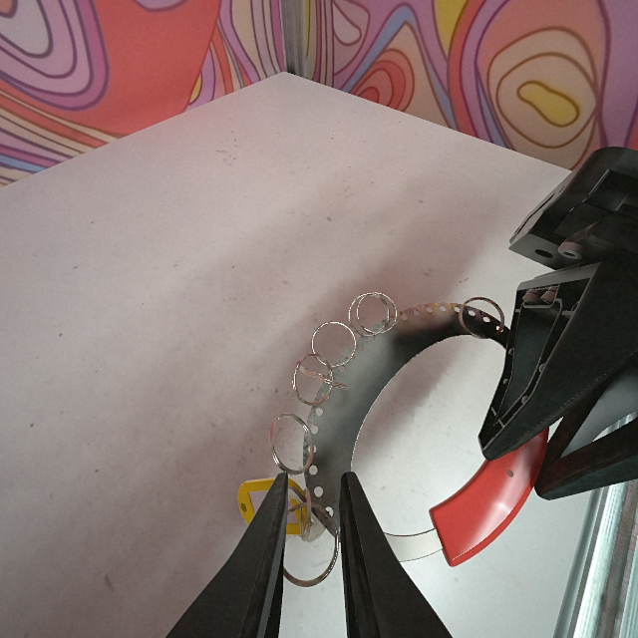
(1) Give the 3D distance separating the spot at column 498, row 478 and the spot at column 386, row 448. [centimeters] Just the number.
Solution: 9.5
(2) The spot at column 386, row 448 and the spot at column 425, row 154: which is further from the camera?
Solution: spot at column 425, row 154
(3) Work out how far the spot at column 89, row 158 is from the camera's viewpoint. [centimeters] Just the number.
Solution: 38.2
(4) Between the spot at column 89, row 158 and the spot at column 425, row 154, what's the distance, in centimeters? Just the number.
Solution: 50.7
